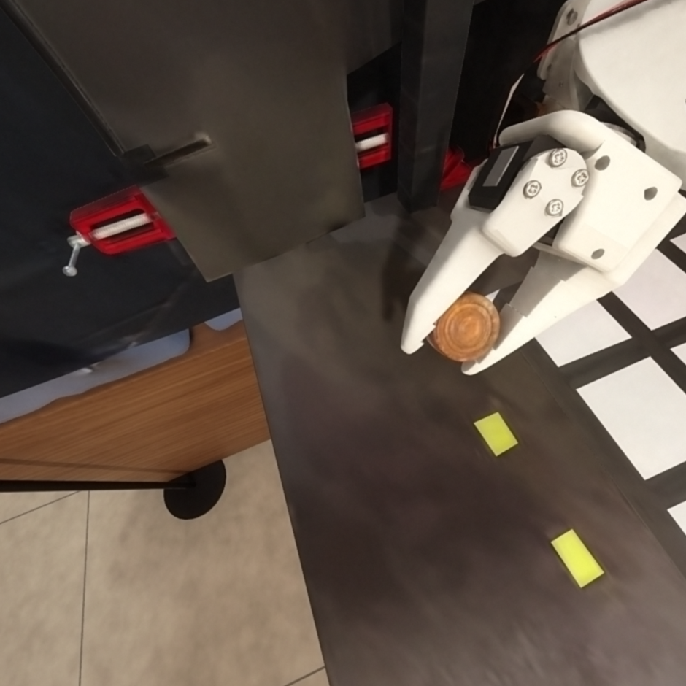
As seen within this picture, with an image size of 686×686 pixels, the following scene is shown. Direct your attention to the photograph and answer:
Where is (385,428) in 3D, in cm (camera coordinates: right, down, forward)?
(2.6, 4.7, 16.7)

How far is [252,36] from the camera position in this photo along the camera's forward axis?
133 mm

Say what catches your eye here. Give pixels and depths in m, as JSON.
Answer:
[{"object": "brown round wooden block", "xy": [457, 325], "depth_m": 0.130}]

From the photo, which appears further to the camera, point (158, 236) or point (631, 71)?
point (158, 236)

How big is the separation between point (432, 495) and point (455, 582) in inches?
1.38

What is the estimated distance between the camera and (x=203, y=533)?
84.2 centimetres

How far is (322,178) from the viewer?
0.197 metres

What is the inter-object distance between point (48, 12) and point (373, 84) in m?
0.209

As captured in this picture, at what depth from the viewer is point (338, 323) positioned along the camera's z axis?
7.89 inches

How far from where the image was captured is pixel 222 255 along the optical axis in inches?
8.56

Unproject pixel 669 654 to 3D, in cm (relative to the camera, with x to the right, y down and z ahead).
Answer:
(13.2, 12.4, 11.3)

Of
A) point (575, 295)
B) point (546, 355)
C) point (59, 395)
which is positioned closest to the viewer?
point (575, 295)

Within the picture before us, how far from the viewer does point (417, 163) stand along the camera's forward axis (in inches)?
7.69

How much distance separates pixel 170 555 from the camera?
832 mm

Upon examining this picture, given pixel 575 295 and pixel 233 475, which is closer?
pixel 575 295

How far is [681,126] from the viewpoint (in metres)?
0.078

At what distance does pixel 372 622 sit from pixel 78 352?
0.344 metres

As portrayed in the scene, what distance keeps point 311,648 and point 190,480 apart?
20.08 inches
